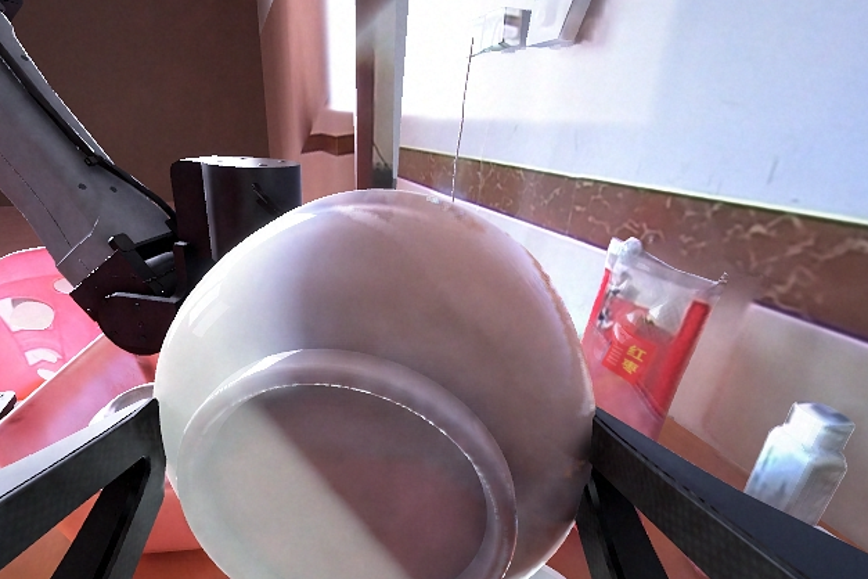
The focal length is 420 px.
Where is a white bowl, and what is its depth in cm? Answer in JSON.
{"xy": [328, 367], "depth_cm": 7.0}
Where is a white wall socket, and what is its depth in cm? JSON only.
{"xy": [493, 28], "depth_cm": 74.0}
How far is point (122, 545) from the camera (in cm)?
7.8
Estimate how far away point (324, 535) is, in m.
0.090
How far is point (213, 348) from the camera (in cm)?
8.2
